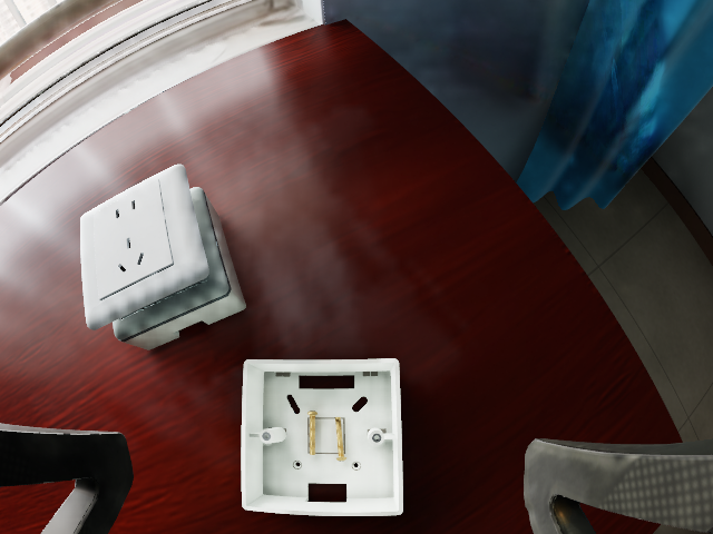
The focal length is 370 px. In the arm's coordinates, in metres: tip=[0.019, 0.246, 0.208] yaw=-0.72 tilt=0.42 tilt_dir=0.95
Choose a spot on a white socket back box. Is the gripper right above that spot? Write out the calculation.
White socket back box: pixel (276, 491)
Going straight down, the gripper lands at: (353, 437)
Gap right in the picture: about -0.048 m
Gap up in the picture: about -0.038 m
Picture right, in the arm's axes = (cos(yaw), sin(yaw)) = (cos(-0.72), sin(-0.72)) = (0.752, -0.659)
Picture up, in the arm's axes = (-sin(yaw), cos(yaw)) = (0.659, 0.752)
Move = gap right * picture right + gap up * picture up = -0.048 * (0.752, -0.659) + (-0.038) * (0.659, 0.752) = (-0.061, 0.003) m
Target = tip + move = (0.019, 0.246) + (-0.061, 0.003) = (-0.042, 0.249) m
Length of the move = sqrt((-0.061)^2 + 0.003^2) = 0.061 m
Lined up (within 0.02 m)? 0.061 >= 0.02, so no
